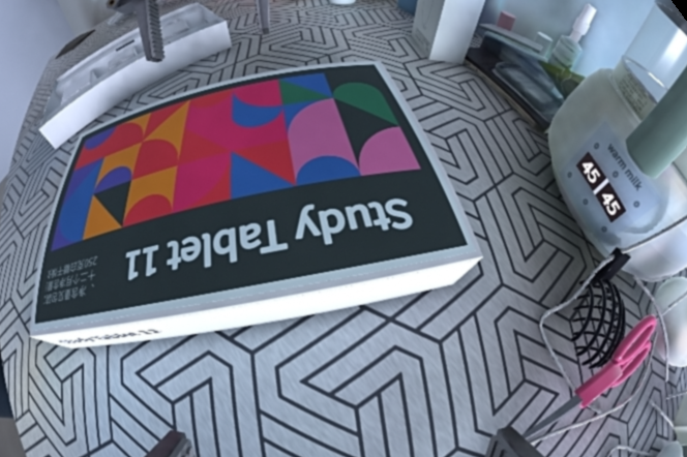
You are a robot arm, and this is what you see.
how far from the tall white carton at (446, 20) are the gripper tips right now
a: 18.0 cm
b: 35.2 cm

b

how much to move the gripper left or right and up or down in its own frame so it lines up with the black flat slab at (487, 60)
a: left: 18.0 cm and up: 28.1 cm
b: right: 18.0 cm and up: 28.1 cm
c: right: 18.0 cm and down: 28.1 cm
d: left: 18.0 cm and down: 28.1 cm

b

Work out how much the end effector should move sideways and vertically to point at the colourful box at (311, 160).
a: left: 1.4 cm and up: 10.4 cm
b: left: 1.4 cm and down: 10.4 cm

a

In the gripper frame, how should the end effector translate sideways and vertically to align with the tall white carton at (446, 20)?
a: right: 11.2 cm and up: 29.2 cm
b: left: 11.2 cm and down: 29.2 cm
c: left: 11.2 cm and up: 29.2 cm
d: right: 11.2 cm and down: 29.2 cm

a

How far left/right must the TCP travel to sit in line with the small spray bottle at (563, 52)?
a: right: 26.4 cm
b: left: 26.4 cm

a

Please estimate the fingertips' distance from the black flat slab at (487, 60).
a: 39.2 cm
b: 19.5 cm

a

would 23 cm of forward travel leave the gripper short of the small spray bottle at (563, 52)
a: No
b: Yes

a

